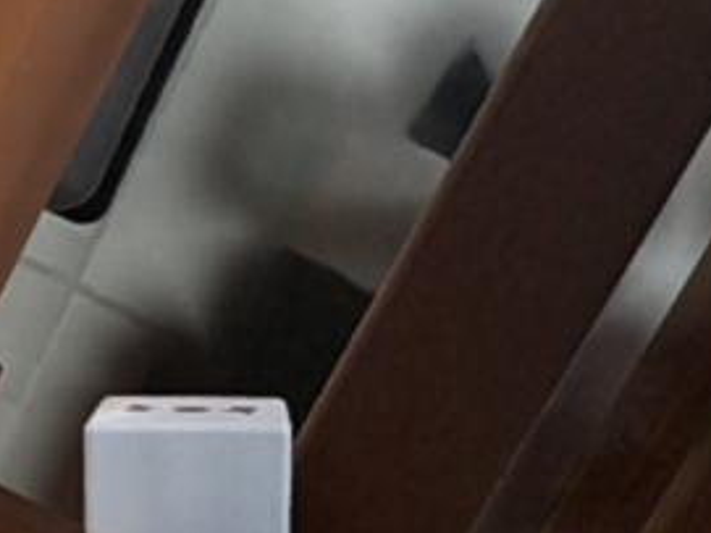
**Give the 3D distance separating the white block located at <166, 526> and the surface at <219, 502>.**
0.7 centimetres

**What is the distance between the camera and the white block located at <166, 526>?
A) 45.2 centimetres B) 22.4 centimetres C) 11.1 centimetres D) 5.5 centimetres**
C

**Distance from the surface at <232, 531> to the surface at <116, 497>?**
1.4 centimetres

